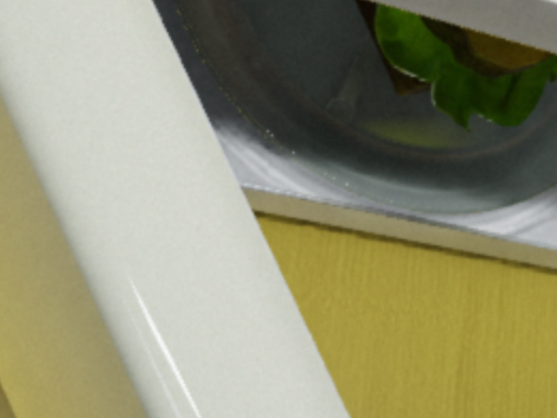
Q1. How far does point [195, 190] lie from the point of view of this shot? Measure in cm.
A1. Roughly 17 centimeters.

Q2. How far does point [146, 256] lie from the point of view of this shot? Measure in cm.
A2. Roughly 17 centimeters.

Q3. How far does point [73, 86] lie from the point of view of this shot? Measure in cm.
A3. Roughly 17 centimeters.

